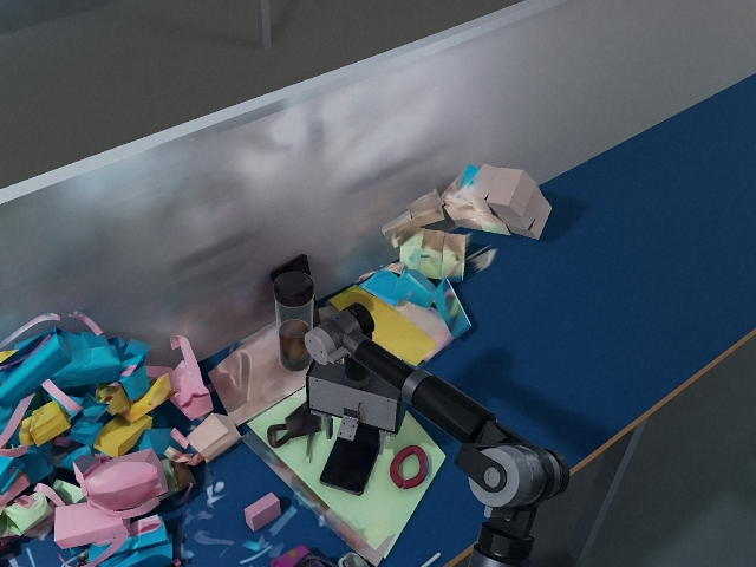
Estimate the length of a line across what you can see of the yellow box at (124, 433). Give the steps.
Physical span ≈ 5.3 cm
Edge pixels: (111, 420), (134, 443)
Apparent span = √((134 - 111)² + (443 - 420)²) = 33 px
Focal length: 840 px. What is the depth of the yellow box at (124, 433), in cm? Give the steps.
Depth = focal length · physical span / apparent span = 840 · 5.3 / 33 = 134.9 cm
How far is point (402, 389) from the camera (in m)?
1.070
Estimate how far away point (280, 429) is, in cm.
145.3
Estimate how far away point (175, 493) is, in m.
1.367
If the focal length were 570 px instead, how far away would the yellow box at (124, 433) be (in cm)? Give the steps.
Depth = focal length · physical span / apparent span = 570 · 5.3 / 33 = 91.5 cm
